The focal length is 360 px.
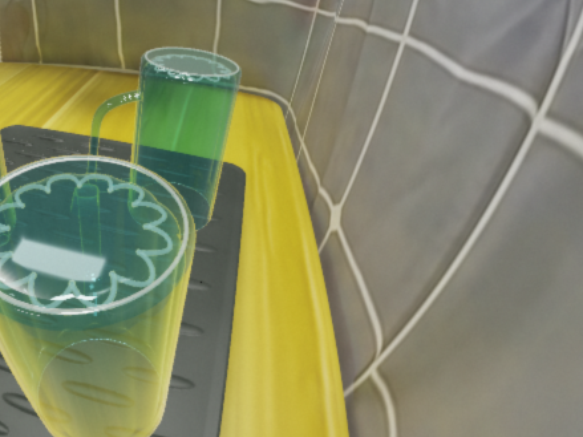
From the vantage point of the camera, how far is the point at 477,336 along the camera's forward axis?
0.459 feet

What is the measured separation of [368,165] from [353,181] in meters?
0.024

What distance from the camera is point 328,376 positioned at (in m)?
0.238

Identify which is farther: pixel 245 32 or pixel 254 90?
pixel 254 90

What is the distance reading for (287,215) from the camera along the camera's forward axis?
364 millimetres

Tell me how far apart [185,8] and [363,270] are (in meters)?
0.463

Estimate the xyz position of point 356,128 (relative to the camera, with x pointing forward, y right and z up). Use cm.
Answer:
(30.8, 5.9, 7.7)

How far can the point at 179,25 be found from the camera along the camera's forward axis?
497mm

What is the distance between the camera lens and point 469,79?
0.183m

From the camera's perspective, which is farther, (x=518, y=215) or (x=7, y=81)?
(x=7, y=81)

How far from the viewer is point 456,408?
136 millimetres

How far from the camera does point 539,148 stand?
12.5 centimetres

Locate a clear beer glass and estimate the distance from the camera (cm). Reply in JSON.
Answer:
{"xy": [109, 308], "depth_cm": 7.2}

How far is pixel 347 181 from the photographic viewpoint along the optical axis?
1.039 ft

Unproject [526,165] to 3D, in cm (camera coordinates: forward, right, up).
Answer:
(13.2, 10.1, 2.1)

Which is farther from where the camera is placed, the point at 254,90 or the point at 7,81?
the point at 254,90

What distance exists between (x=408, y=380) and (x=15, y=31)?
2.395 ft

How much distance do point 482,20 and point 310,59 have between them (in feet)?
1.227
